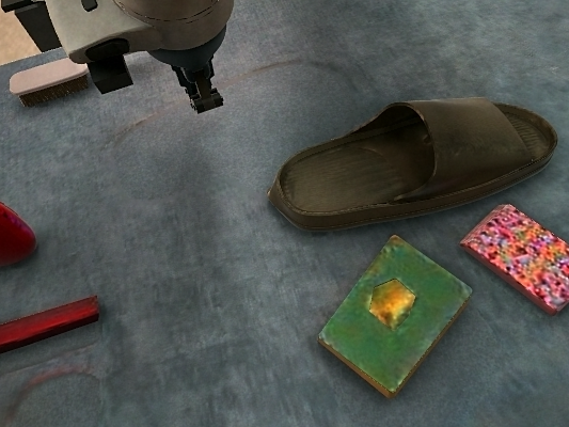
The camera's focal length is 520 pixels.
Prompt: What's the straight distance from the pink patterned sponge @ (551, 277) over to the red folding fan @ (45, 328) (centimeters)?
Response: Approx. 47.0 centimetres.

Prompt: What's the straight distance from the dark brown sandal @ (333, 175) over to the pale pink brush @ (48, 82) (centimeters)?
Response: Approx. 39.1 centimetres.

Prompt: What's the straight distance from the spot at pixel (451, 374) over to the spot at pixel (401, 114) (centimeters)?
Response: Approx. 25.6 centimetres.

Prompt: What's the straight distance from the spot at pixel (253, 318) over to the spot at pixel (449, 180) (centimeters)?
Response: Approx. 22.3 centimetres.

